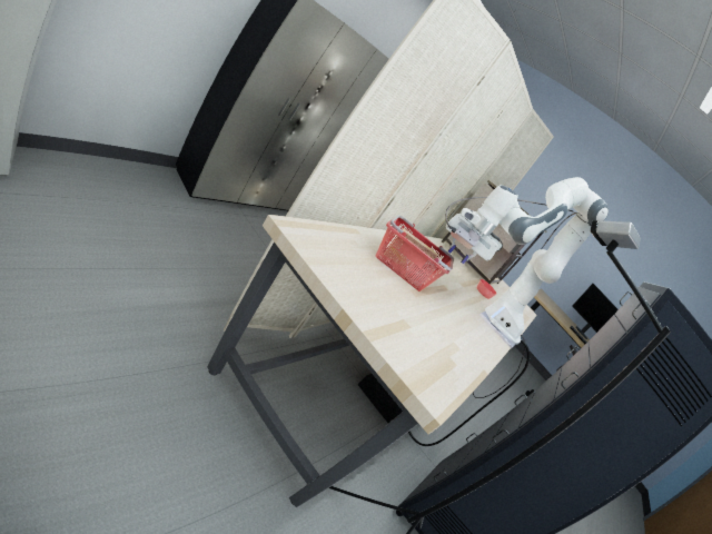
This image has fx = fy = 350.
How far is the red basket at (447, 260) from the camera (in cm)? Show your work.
Actual span: about 24.6 cm
Edge pixels: (385, 232), (440, 276)
Span in the image = sqrt((440 - 385)^2 + (276 - 232)^2) = 70 px
Depth = focal length * actual span / span in the image = 350 * 24.6 / 70 = 123.0 cm
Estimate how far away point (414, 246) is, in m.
1.178
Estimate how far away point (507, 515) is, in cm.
98.1
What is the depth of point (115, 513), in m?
0.701
